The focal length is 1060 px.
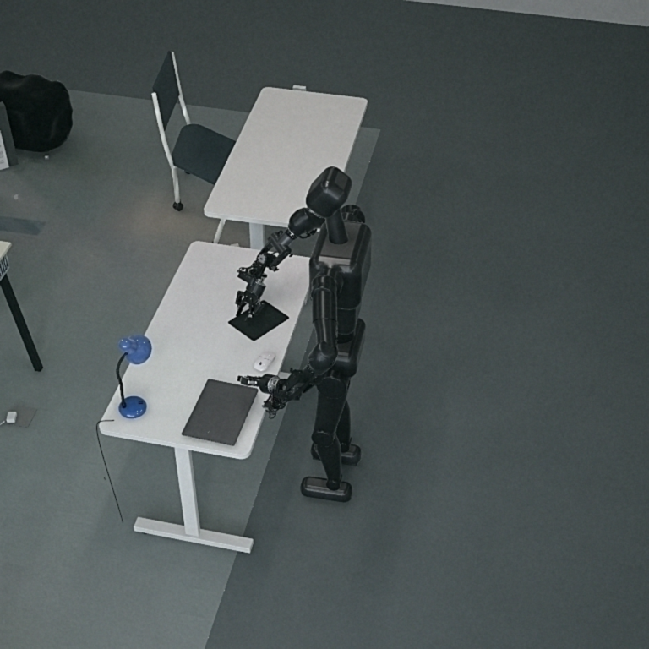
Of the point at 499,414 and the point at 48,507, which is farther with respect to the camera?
the point at 499,414

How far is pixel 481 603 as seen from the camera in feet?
14.333

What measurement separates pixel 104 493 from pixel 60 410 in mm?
584

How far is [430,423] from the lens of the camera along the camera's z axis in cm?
509.7

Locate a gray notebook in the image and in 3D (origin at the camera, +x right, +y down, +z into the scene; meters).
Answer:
(220, 424), at (-0.395, 0.382, 4.055)

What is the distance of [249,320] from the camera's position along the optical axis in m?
4.511

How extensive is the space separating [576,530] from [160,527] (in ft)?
5.947

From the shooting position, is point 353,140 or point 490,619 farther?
point 353,140

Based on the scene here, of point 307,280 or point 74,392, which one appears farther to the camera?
point 74,392

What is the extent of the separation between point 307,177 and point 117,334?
4.234 ft

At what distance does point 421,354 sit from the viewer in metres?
5.448

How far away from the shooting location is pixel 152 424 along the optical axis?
407.5cm

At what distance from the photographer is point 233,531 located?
462.2 centimetres

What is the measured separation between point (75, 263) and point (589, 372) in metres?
2.861

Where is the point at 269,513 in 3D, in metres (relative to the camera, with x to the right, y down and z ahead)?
(-0.241, 0.836, 4.697)

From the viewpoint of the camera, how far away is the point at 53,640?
4226 mm

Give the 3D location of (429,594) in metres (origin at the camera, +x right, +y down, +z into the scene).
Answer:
(0.436, 1.119, 4.399)

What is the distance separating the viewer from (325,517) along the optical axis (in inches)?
184.38

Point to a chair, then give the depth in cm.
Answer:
(198, 141), 607.4 cm

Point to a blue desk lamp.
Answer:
[135,406]
